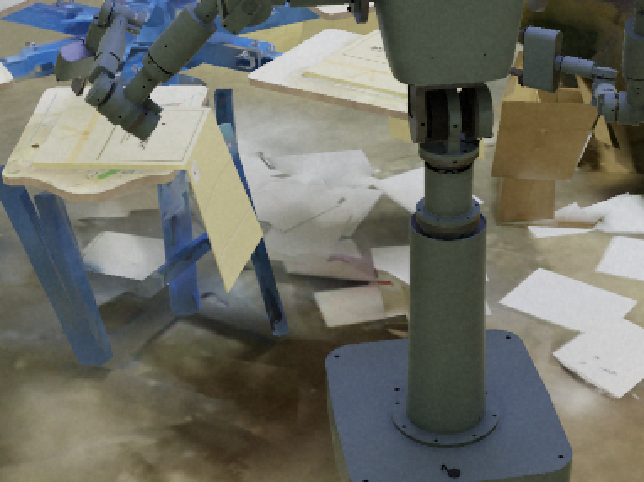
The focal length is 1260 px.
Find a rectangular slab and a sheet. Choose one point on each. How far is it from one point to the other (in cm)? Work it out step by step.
Rectangular slab: pixel (83, 147), depth ≈ 273.7 cm
Sheet: pixel (289, 214), depth ≈ 440.5 cm
Offset across the image ≈ 27.6 cm
Depth offset = 440.5 - 273.7 = 166.8 cm
Straight-line distance = sqrt(offset across the image^2 + depth offset^2) = sqrt(27.6^2 + 166.8^2) = 169.1 cm
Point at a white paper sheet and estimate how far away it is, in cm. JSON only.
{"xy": [617, 351], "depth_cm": 370.6}
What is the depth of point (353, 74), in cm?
309.3
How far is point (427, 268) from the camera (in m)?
2.62
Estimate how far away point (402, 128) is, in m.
3.55
